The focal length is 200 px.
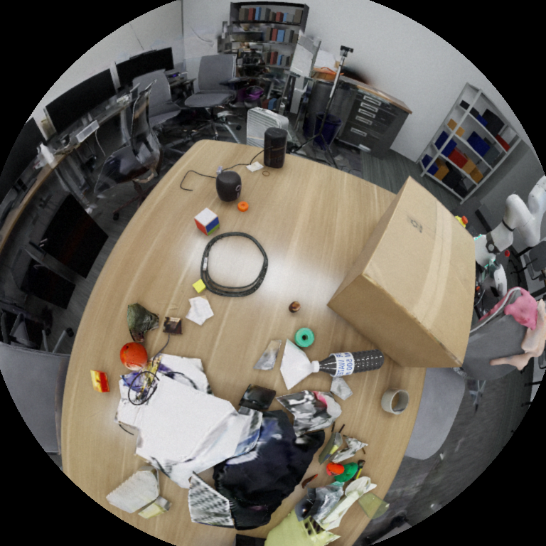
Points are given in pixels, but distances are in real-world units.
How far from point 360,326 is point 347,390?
18.8 cm

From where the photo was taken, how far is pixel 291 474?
1.083 feet

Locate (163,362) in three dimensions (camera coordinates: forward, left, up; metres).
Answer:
(0.446, 0.295, -0.243)

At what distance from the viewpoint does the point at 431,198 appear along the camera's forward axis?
1.513ft

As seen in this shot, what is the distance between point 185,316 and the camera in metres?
0.506

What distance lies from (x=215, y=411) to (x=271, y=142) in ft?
2.893

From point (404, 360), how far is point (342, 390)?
208 millimetres

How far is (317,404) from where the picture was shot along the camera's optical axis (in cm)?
43.7

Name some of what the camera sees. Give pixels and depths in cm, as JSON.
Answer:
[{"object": "foil wrapper", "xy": [319, 414], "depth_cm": 43.0}, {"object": "black pouch", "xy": [252, 397], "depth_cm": 41.3}, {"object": "water bottle", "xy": [372, 363], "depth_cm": 45.1}, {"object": "cardboard box", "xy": [399, 296], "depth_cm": 31.4}, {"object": "black cloth", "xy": [247, 494], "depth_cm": 27.0}, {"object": "white papers", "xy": [198, 439], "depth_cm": 34.5}]

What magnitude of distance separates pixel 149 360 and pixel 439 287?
748 millimetres

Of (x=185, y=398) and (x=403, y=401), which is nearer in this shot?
(x=185, y=398)

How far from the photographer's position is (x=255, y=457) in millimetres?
336

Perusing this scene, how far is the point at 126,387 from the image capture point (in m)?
0.397

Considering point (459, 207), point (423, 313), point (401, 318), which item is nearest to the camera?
point (423, 313)

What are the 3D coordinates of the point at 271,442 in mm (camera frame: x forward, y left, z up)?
(365, 3, -415)

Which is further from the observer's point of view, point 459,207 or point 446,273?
point 459,207

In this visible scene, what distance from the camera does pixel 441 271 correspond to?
0.349m

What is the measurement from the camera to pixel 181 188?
0.682 metres
